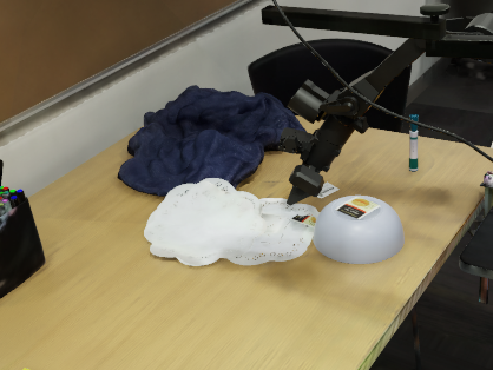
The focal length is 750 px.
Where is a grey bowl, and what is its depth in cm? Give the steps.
Location: (373, 236)
Opposite edges: (313, 229), (403, 229)
Size in pixels = 403 - 313 = 90 px
True size ≈ 16.3 cm
Depth = focal length × true size / size in pixels = 750 × 16.3 / 90 = 135.8 cm
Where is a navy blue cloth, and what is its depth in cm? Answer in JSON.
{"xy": [241, 138], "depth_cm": 187.1}
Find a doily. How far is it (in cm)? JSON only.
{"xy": [190, 239], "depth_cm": 150.9}
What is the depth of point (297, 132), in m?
1.47
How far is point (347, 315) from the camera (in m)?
1.25
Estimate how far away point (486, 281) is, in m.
1.29
